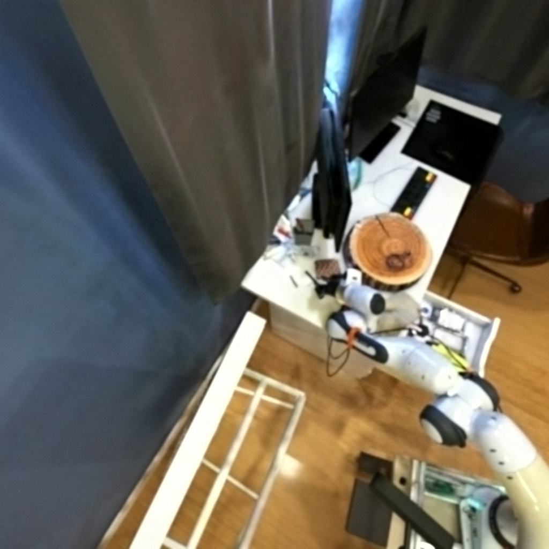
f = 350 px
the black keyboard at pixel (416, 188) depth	5.4ft.
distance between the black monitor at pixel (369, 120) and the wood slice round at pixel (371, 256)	2.0ft.
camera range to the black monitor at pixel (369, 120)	5.2ft.
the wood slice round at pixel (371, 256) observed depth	4.8ft.
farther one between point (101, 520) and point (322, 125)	Point (101, 520).
